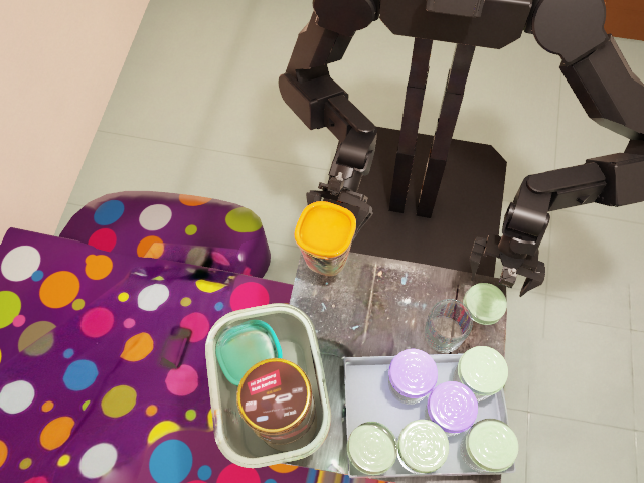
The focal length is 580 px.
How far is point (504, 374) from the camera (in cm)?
114.4
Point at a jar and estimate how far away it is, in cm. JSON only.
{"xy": [447, 332], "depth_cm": 131.5}
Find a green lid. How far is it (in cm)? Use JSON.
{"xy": [489, 373], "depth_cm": 114.6}
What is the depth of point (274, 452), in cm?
121.5
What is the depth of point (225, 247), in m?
1.96
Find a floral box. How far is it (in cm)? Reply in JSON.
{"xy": [329, 268], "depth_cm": 124.3}
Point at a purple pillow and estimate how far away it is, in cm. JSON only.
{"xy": [122, 213], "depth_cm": 202.5}
